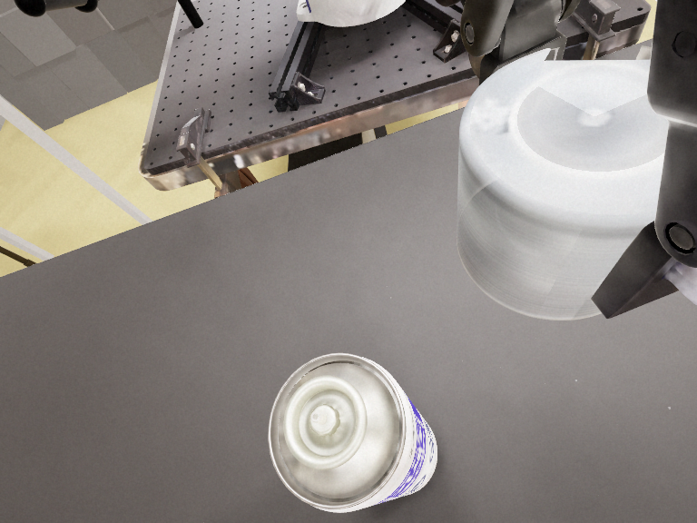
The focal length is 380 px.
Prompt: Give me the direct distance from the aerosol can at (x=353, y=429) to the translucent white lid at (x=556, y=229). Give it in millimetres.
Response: 103

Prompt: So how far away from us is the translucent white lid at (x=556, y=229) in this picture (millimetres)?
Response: 77

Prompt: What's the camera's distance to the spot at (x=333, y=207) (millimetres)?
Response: 427

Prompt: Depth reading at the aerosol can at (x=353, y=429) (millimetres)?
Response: 141

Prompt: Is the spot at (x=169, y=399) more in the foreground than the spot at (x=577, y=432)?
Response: no

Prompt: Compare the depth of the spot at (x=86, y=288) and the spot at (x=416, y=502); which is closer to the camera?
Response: spot at (x=416, y=502)

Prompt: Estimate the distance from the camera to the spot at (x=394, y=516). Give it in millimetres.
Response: 270

